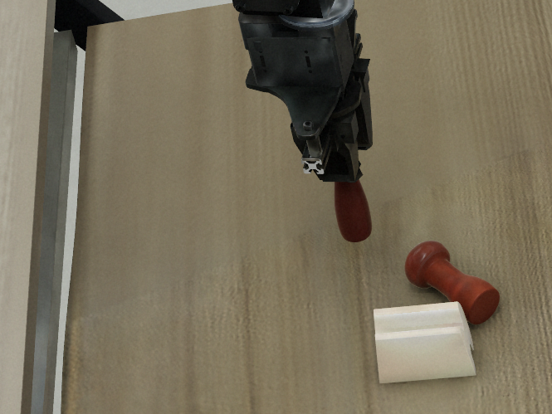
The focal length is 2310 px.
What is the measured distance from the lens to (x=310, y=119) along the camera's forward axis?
1.158 meters

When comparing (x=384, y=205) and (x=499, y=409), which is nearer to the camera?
(x=499, y=409)

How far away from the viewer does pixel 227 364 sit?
1278mm

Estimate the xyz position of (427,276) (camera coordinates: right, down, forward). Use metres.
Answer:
(0.084, 0.039, 1.277)

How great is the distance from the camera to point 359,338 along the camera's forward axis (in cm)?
127.5

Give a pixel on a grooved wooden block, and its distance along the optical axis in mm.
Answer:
[439,353], 1228 mm

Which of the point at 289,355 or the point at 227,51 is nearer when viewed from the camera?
the point at 289,355

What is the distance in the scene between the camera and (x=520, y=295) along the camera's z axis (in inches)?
50.27

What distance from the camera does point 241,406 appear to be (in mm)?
1253

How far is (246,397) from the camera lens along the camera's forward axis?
1257mm

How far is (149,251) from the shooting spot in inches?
53.44

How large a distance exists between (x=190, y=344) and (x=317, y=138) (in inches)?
7.54

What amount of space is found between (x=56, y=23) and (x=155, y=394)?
0.351 m

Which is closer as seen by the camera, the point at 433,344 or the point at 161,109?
the point at 433,344

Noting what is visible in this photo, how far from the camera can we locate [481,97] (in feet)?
4.612

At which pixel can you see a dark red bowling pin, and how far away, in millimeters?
(353, 195), 1235 millimeters

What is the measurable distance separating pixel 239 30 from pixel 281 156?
0.435 feet

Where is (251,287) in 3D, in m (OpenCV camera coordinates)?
(-0.014, 0.046, 1.320)

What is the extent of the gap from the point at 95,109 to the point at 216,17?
4.28 inches
